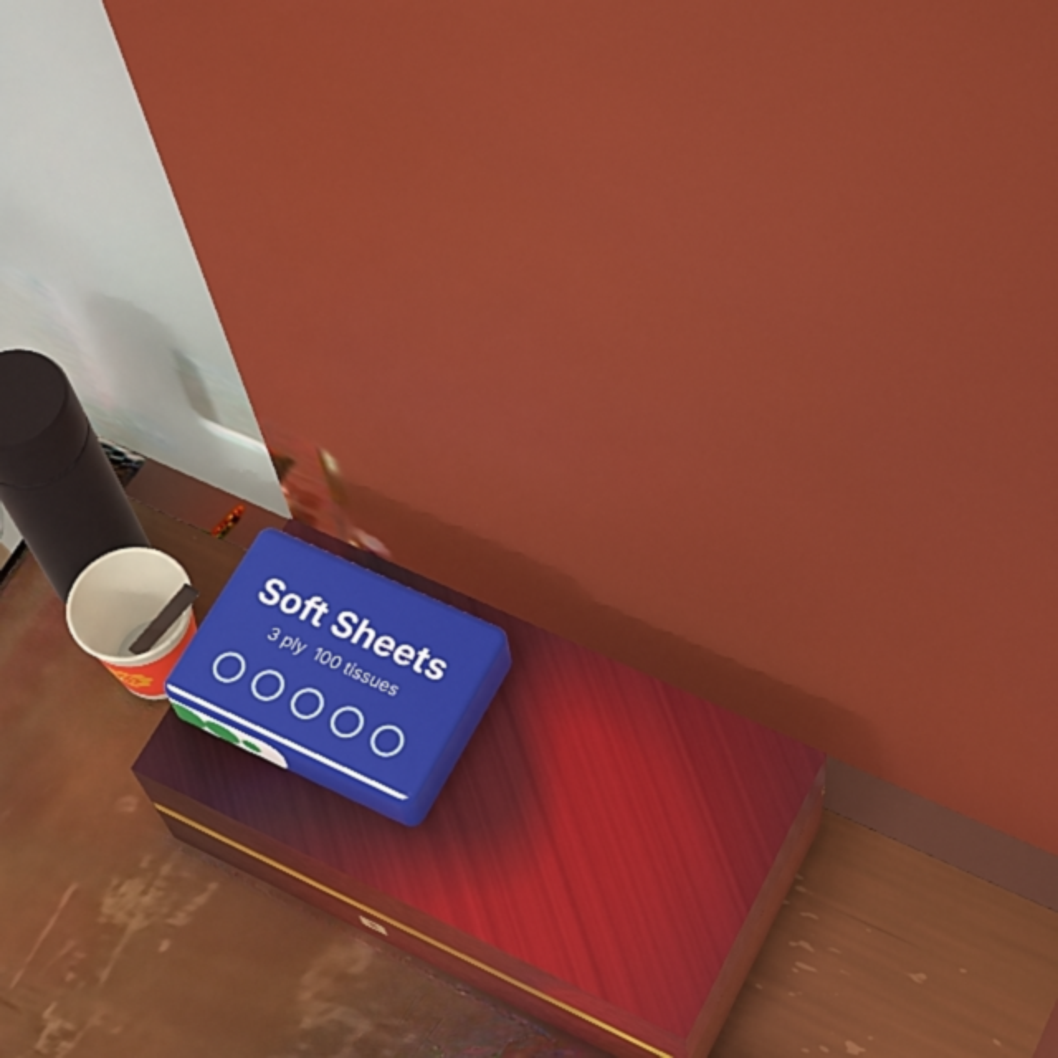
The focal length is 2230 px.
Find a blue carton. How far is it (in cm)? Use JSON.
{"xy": [352, 726], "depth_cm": 119.5}
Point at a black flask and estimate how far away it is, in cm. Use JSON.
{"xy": [100, 514], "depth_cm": 130.6}
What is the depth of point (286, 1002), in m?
1.279
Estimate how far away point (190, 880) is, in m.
1.319
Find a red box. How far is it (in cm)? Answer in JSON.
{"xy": [597, 1034], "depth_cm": 122.4}
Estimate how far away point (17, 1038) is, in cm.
128.2
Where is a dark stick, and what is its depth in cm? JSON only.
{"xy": [144, 645], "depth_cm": 136.3}
